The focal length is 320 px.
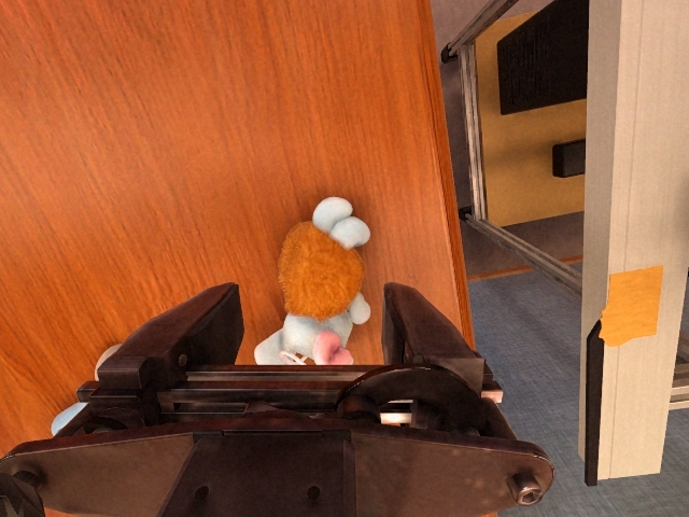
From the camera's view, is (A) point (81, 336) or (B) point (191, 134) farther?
(A) point (81, 336)

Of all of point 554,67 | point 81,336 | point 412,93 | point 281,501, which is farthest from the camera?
point 554,67

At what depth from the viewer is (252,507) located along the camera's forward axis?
0.145ft

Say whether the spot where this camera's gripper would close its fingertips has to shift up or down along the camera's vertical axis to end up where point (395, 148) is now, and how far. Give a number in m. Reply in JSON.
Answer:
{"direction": "up", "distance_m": 0.075}

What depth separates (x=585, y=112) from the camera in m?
0.580

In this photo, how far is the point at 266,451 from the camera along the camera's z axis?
53 millimetres

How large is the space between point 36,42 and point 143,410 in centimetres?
18.4

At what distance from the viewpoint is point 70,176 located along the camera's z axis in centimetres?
16.7

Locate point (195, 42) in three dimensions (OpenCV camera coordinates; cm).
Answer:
(-6.8, -9.9, 14.7)

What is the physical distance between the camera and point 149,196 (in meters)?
0.170

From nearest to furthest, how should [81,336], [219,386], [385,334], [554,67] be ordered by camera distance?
[219,386] < [385,334] < [81,336] < [554,67]

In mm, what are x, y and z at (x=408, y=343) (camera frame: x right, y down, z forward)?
(16, 21, 79)

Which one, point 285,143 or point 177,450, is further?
point 285,143

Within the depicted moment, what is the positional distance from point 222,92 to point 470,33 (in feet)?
1.712

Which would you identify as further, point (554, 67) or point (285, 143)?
point (554, 67)

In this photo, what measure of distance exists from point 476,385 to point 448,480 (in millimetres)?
20

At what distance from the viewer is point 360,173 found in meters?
0.164

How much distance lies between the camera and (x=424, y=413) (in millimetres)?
71

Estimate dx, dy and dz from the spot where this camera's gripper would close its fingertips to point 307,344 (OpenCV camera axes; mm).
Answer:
(-6, 22, 36)

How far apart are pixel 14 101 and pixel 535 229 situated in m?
0.915

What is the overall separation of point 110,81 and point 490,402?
0.666 feet

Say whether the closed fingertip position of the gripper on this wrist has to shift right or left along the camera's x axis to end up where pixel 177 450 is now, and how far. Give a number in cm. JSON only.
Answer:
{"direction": "left", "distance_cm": 1.7}

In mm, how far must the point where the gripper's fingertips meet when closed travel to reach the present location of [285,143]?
88

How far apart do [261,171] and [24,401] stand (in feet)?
0.748

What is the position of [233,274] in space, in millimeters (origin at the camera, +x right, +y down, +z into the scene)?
(-64, 9, 183)

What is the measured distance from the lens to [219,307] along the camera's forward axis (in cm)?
9.8

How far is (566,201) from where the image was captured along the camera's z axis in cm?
63.3
